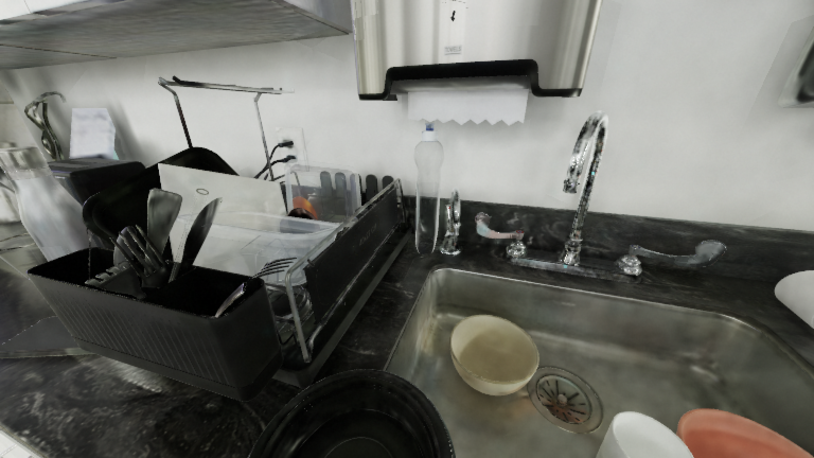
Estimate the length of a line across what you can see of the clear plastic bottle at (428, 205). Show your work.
Real size ≈ 24.1 cm
Opposite edges: (428, 141), (428, 254)
Apparent size = 254 - 141 = 113 px
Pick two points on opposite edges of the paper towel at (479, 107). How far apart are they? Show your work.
Real size ≈ 19.3 cm
Opposite edges: (408, 107), (525, 107)
Apparent size = 525 - 408 = 117 px
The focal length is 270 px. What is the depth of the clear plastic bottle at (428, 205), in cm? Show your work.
Distance = focal length · real size / apparent size = 270 · 24.1 / 113 = 57.6 cm
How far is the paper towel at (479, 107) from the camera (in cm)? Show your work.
Distance = focal length · real size / apparent size = 270 · 19.3 / 117 = 44.5 cm
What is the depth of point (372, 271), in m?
0.531
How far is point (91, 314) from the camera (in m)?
0.279
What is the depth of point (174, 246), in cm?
36.0
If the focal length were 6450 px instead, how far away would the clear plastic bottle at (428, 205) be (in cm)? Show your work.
Distance = focal length · real size / apparent size = 6450 · 24.1 / 113 = 1375.6 cm
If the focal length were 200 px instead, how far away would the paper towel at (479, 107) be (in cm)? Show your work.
Distance = focal length · real size / apparent size = 200 · 19.3 / 117 = 33.0 cm
